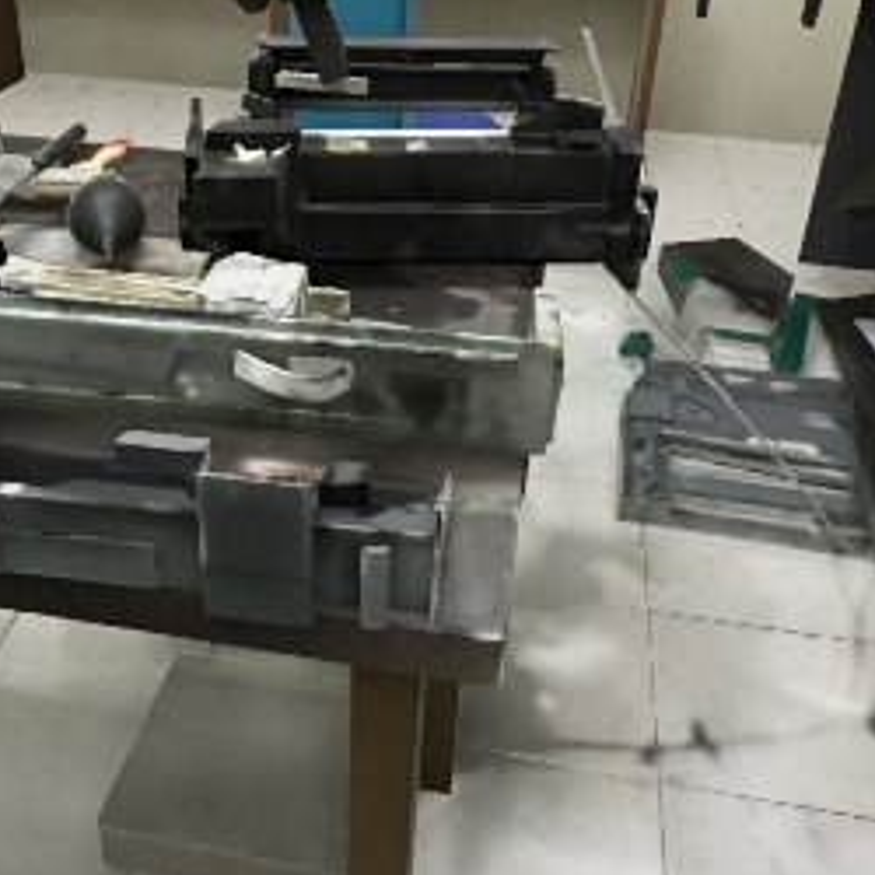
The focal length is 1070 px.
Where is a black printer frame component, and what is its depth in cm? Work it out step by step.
Location: (579, 169)
Edges: (185, 134), (647, 168)
Span in pixels = √((647 − 185)² + (168 − 134)²) = 463 px
Physical span ≈ 34.8 cm
Distance = focal length × physical span ÷ span in pixels = 1070 × 34.8 ÷ 463 = 80.4 cm
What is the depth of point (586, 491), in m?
1.770
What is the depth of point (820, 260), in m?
2.532
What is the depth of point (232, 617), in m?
0.503
